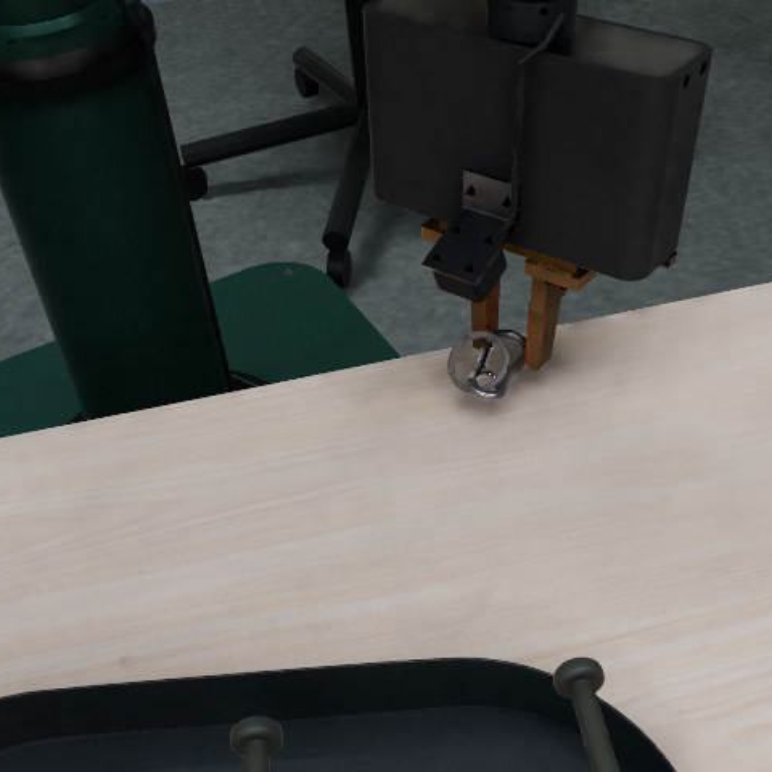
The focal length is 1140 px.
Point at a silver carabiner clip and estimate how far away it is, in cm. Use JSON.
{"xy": [488, 346], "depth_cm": 54.6}
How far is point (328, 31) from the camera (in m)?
2.31
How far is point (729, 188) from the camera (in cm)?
179.2
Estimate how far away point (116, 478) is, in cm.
52.5
